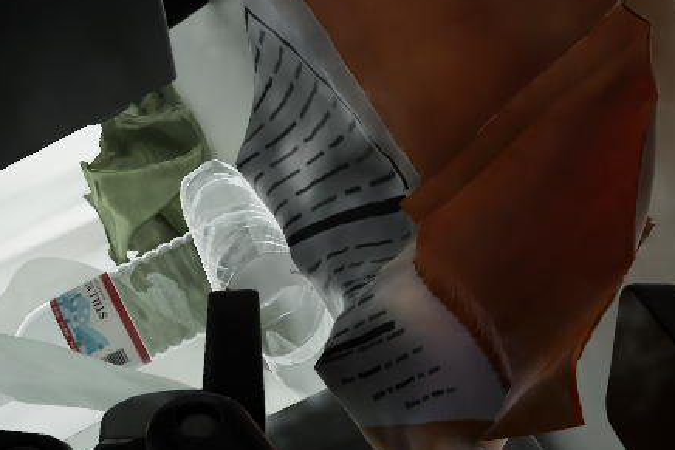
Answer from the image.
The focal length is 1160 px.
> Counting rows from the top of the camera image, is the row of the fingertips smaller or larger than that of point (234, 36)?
larger
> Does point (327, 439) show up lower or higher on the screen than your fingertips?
lower
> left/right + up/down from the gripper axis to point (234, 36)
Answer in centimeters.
2.3cm to the left, then 2.0cm down
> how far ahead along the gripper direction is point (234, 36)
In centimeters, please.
approx. 32.8cm
